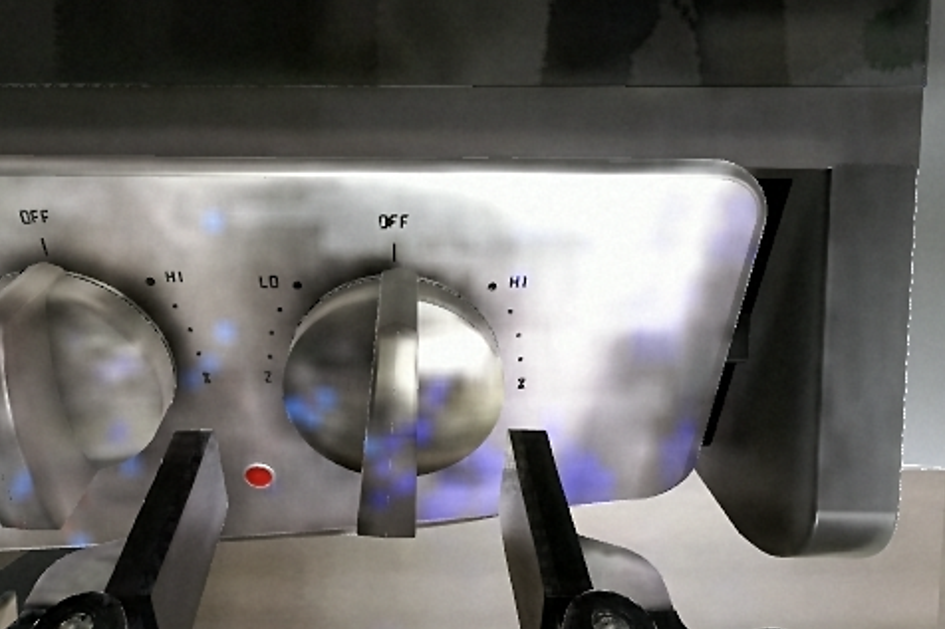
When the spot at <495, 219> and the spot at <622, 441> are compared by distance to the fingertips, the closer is the spot at <495, 219>.
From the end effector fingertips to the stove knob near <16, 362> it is 70 millimeters.
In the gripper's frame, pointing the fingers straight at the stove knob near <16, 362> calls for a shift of 68 millimeters to the left and 18 millimeters up.
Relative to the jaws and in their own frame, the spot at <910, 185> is 115 millimeters to the right, 45 millimeters up and 34 millimeters forward.
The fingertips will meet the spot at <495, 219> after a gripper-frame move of 28 millimeters to the right, 37 millimeters up and 34 millimeters forward.
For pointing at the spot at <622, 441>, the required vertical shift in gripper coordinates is down.
